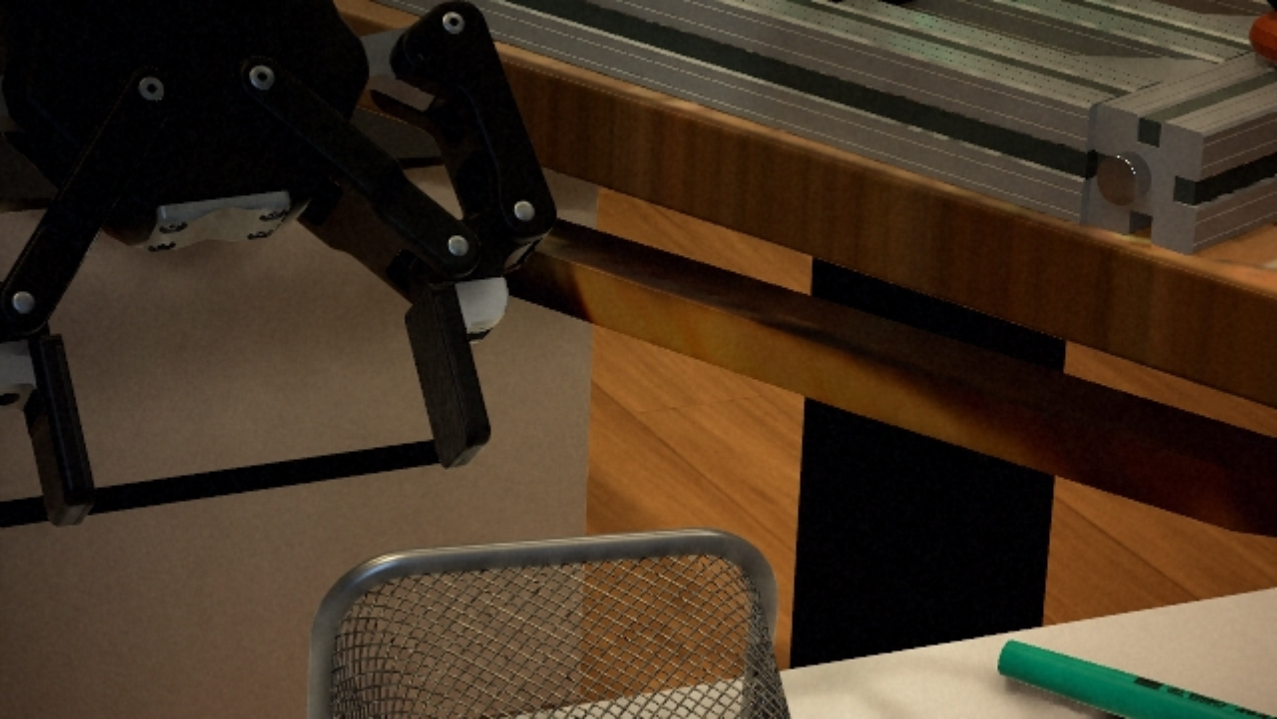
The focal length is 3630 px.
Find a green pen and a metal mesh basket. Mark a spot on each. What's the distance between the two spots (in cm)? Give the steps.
Green pen: at (1040, 662), depth: about 92.6 cm
Metal mesh basket: at (653, 544), depth: about 76.8 cm
Offset across the image: about 10.6 cm
Depth offset = 92.6 - 76.8 = 15.8 cm
Straight-line distance = sqrt(offset across the image^2 + depth offset^2) = sqrt(10.6^2 + 15.8^2) = 19.0 cm
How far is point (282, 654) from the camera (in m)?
2.257
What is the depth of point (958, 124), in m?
1.164
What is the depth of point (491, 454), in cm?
227.4
